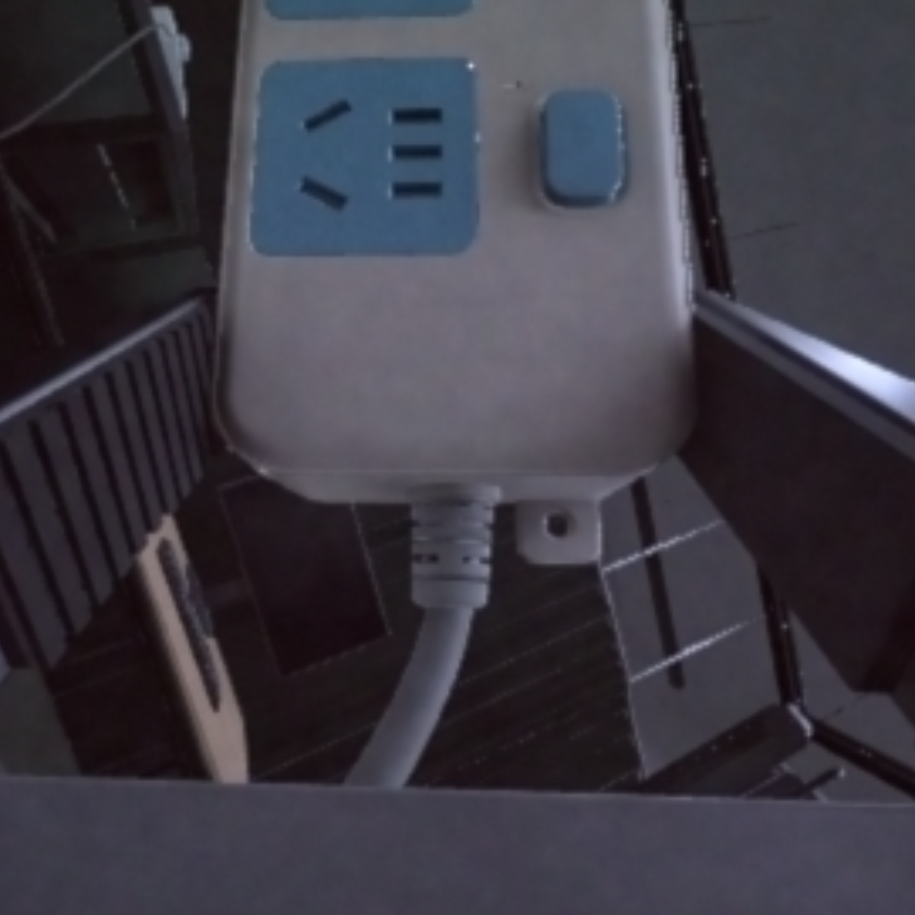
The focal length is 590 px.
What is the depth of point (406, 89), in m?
0.092
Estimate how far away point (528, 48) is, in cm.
9.3
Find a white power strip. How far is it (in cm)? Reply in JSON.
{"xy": [501, 292], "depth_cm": 8.5}
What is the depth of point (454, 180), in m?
0.089
